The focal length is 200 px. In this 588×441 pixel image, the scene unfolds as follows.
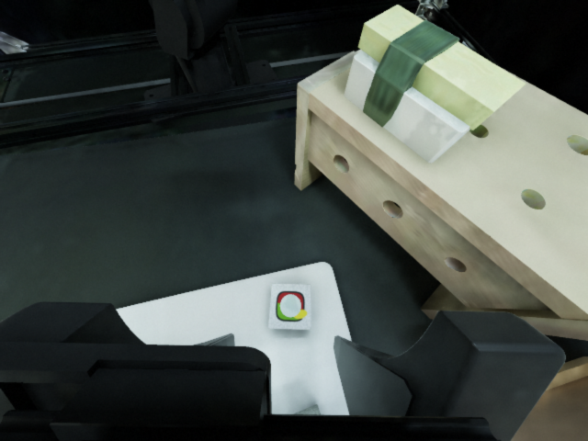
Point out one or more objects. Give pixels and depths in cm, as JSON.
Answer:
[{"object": "egg sushi", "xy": [435, 73], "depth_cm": 9.3}]

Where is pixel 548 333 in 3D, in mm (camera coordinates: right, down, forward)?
(136, 60, 108)

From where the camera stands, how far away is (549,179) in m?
0.113

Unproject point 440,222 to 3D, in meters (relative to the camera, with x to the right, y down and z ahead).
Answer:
(0.090, 0.001, 0.124)

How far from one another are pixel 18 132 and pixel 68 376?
0.408 metres

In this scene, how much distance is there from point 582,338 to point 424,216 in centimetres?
8.6

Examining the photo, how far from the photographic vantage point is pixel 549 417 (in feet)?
0.479

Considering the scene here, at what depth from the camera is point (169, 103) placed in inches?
10.95

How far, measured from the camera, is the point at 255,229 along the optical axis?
0.233m

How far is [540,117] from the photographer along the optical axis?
13.1 cm

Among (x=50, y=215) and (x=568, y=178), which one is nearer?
(x=568, y=178)

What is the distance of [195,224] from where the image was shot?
23.4 cm

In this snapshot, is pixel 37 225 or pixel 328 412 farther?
pixel 37 225

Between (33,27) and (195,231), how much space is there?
0.420m

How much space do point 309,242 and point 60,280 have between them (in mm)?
262

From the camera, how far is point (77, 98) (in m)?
0.306

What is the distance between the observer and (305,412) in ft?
0.534

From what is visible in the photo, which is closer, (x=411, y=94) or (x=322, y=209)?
(x=411, y=94)
